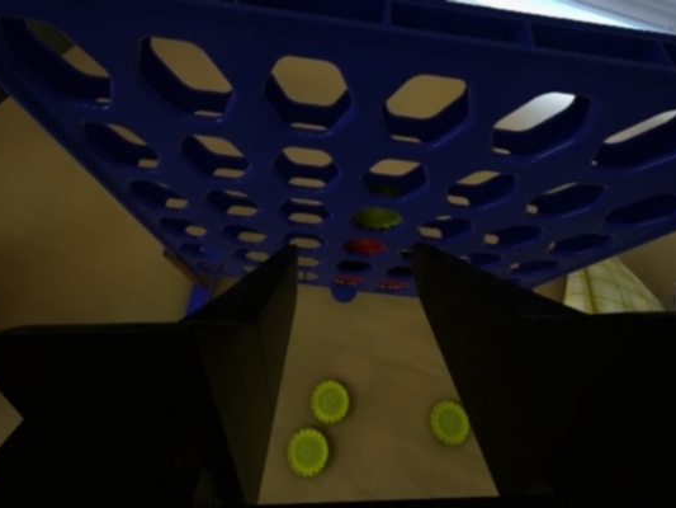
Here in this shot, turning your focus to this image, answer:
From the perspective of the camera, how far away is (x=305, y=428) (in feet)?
0.80

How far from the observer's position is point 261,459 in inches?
2.76

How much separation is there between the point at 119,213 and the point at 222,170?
114mm

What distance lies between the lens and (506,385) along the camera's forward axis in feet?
0.22

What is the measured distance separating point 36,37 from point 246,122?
0.07 metres

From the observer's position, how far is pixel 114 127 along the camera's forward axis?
1.119ft

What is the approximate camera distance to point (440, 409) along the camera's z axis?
261mm

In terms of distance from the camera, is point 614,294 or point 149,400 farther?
point 614,294

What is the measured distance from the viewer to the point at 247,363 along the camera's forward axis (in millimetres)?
57

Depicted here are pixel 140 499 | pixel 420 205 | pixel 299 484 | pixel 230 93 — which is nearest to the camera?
pixel 140 499

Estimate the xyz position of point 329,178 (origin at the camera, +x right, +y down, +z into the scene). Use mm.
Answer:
(-4, -35, 136)

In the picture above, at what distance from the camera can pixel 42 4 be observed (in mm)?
65

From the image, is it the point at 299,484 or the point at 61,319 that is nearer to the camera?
the point at 299,484

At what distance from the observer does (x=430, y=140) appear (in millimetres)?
112

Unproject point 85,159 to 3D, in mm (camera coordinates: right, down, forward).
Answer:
(-100, -37, 114)

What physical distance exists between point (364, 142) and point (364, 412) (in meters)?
0.23

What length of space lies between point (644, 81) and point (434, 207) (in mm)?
68
